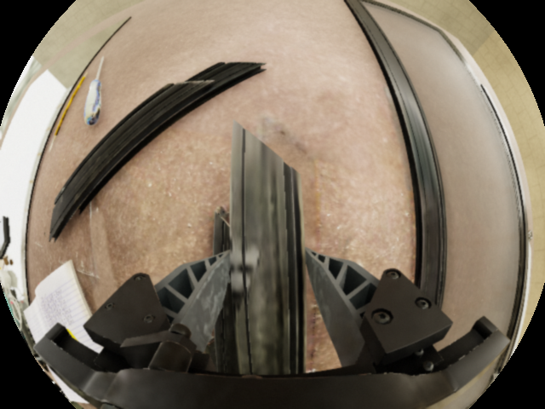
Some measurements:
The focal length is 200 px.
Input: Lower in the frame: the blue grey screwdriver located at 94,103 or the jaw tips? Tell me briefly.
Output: In the frame, the jaw tips appear lower than the blue grey screwdriver located at 94,103.
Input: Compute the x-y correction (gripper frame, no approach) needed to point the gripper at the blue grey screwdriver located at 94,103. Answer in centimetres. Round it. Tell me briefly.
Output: Shift 27 centimetres left and 17 centimetres up.
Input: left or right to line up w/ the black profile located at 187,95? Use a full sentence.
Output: In the photo, the black profile located at 187,95 is found to the left of the gripper.
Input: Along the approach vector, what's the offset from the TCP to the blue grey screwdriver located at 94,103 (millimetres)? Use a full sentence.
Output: Projected onto the approach axis, the distance from the fingertips to the blue grey screwdriver located at 94,103 comes to 103 millimetres.
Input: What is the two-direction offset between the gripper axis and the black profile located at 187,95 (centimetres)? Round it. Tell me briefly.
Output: Go 9 centimetres left and 14 centimetres up.
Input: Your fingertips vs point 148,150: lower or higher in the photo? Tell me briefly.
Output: The fingertips are lower in the photo.
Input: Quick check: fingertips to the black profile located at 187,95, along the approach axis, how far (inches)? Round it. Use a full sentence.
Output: The forward offset of the black profile located at 187,95 from the gripper's fingertips along the approach axis is 3 inches.
